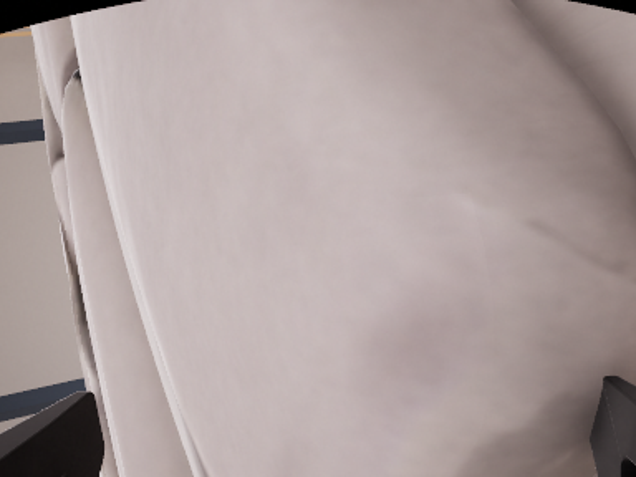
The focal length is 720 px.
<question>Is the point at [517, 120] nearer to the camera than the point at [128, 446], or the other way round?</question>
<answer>point at [517, 120]</answer>
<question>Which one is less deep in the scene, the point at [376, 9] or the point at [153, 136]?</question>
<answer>point at [376, 9]</answer>
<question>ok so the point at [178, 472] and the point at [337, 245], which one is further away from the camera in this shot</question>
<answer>point at [178, 472]</answer>
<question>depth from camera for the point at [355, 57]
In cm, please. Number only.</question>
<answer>13.7</answer>
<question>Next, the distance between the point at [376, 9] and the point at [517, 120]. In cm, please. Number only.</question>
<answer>3.9</answer>
